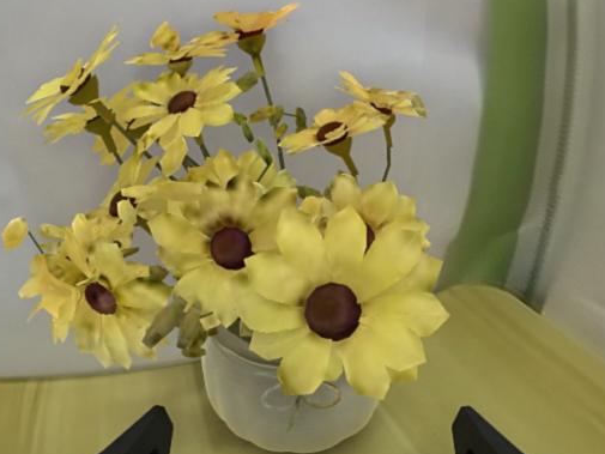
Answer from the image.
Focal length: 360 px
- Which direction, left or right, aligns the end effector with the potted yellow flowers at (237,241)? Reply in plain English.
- Left, as far as I can tell.
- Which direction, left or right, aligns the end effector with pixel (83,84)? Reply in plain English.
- Left, as far as I can tell.
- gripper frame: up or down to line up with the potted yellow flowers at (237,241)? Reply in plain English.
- Shift up.
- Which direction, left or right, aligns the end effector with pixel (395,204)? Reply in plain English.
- Right, as far as I can tell.
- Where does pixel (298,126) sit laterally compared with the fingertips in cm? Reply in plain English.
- Close to 0.6 cm to the left.
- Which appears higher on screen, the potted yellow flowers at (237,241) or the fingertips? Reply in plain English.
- In the 2D image, the potted yellow flowers at (237,241) appears higher than the fingertips.
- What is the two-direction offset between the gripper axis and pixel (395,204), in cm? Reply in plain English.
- Shift 2.4 cm to the right and 6.8 cm up.
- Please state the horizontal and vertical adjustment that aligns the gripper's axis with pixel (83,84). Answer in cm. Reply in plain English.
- In gripper coordinates, pointing the fingers straight at pixel (83,84) calls for a shift of 6.5 cm to the left and 10.6 cm up.
